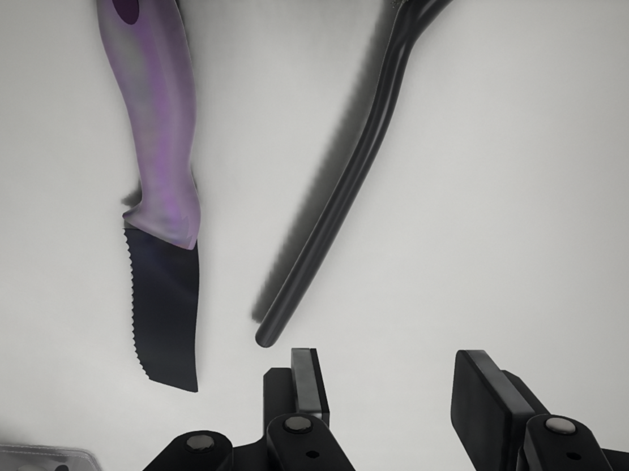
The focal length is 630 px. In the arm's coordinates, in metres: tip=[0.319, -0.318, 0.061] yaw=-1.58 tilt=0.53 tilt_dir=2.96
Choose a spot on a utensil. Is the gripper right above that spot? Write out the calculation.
Utensil: pixel (396, 65)
Spot straight below the gripper: (375, 156)
Offset right in the image ≈ 0.003 m
Offset up in the image ≈ 0.037 m
Image right, in the arm's axes = (cos(yaw), sin(yaw)) = (cos(-1.58), sin(-1.58)) = (-0.009, -1.000)
Image up, in the arm's axes = (-sin(yaw), cos(yaw)) = (1.000, -0.009)
Move = offset right × image right + offset up × image up = 0.003 × (-0.009, -1.000) + 0.037 × (1.000, -0.009) = (0.037, -0.003) m
Target = tip + move = (0.319, -0.318) + (0.037, -0.003) = (0.356, -0.321) m
Length of the move = √(0.037² + (-0.003)²) = 0.037 m
Lined up (within 0.02 m)? 0.037 ≥ 0.02, so no
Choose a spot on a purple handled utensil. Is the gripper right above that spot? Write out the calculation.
Purple handled utensil: pixel (162, 104)
Spot straight below the gripper: (375, 156)
Offset right in the image ≈ -0.080 m
Offset up in the image ≈ 0.018 m
Image right, in the arm's axes = (cos(yaw), sin(yaw)) = (cos(-1.58), sin(-1.58)) = (-0.009, -1.000)
Image up, in the arm's axes = (-sin(yaw), cos(yaw)) = (1.000, -0.009)
Move = offset right × image right + offset up × image up = -0.080 × (-0.009, -1.000) + 0.018 × (1.000, -0.009) = (0.019, 0.080) m
Target = tip + move = (0.319, -0.318) + (0.019, 0.080) = (0.338, -0.238) m
Length of the move = √(0.019² + 0.080²) = 0.082 m
Lined up (within 0.02 m)? 0.082 ≥ 0.02, so no
